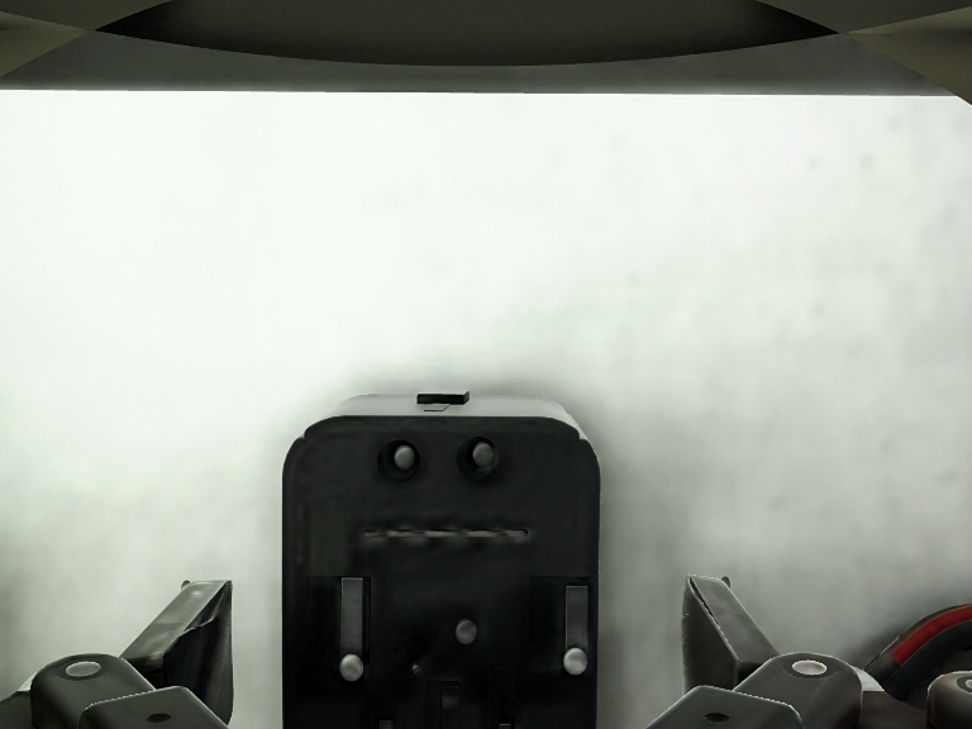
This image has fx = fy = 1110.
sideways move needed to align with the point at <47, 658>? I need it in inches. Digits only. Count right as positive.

-3.1

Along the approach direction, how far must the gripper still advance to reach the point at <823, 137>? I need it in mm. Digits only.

25

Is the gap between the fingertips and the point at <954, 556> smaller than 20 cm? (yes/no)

Yes.

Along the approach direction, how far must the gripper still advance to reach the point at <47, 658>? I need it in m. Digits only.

0.022

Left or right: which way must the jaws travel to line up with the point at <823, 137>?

right

